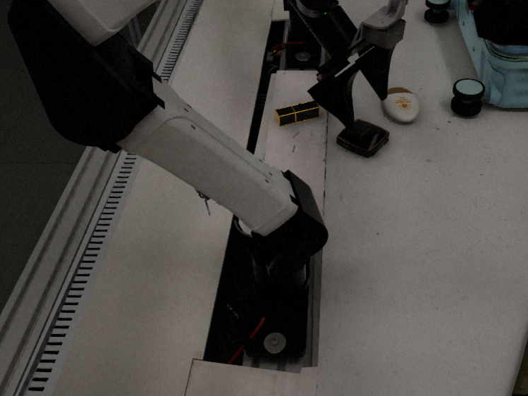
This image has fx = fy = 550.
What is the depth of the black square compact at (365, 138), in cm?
93.0
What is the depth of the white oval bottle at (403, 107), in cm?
95.4
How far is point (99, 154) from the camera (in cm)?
90.1
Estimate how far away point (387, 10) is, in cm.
74.1
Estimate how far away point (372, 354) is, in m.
0.635
